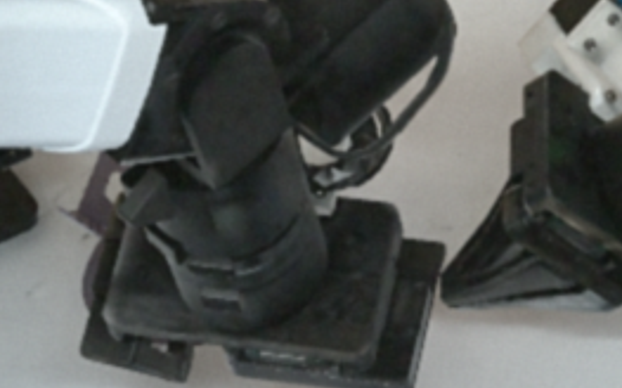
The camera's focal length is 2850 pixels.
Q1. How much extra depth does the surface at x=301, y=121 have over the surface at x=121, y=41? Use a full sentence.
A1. The front-to-back separation from the surface at x=121, y=41 back to the surface at x=301, y=121 is 14.4 cm.

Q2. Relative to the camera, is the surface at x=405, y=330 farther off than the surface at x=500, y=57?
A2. No.

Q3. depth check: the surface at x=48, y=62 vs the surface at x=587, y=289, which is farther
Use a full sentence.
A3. Depth comparison of the surface at x=48, y=62 and the surface at x=587, y=289: the farther is the surface at x=587, y=289.

